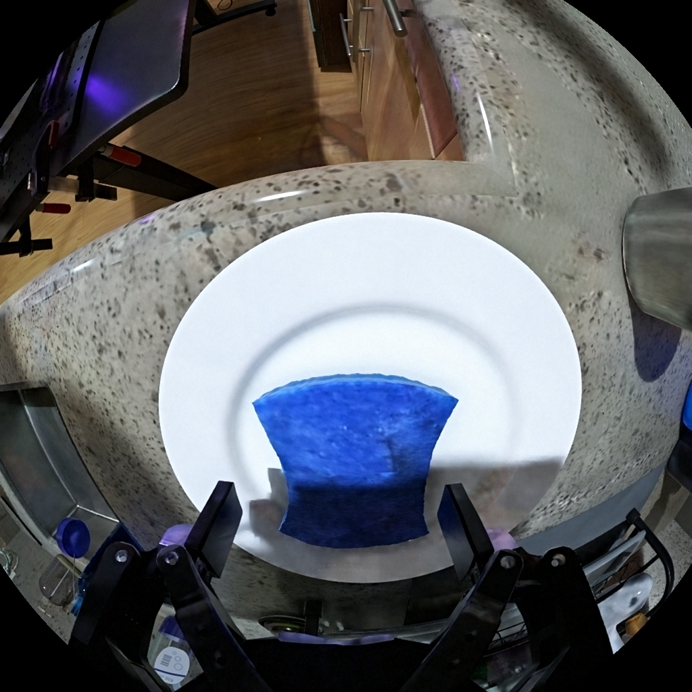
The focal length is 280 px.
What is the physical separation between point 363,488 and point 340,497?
0.49 inches

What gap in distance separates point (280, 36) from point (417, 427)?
1505 mm

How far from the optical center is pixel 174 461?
0.400 feet

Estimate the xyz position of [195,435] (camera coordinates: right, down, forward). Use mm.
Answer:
(-75, 45, 122)

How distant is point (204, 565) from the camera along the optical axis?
67 millimetres

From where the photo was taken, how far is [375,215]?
8.9cm

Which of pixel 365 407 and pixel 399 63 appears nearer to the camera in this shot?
pixel 365 407

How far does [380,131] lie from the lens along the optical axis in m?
0.468

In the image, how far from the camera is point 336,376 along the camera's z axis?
0.115 m

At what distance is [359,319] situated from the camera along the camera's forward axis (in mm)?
116

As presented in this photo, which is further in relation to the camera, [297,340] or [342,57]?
[342,57]

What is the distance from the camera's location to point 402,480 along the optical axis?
0.115 m

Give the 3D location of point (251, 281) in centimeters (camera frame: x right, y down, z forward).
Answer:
(-3.5, -2.4, 9.9)

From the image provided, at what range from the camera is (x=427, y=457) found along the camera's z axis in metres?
0.113

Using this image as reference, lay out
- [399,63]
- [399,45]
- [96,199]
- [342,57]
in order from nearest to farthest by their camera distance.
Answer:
[399,45], [399,63], [342,57], [96,199]

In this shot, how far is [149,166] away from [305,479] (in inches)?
25.47

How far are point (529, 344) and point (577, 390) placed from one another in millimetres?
42

